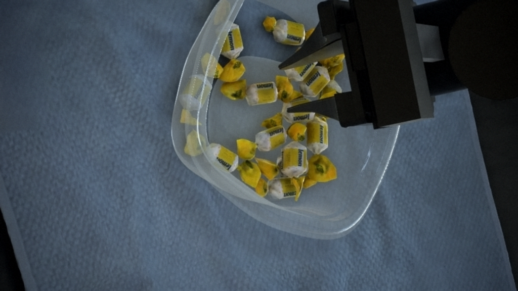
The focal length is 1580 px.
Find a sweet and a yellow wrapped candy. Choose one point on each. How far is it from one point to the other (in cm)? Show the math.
Sweet: at (257, 90), depth: about 107.7 cm
Yellow wrapped candy: at (281, 28), depth: about 109.5 cm
Gap across the image: about 4.7 cm
Depth gap = 109.5 - 107.7 = 1.8 cm
Total distance = sqrt(gap across the image^2 + depth gap^2) = sqrt(4.7^2 + 1.8^2) = 5.0 cm
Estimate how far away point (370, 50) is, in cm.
88.2
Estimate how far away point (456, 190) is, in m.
1.209
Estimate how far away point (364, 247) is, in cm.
114.5
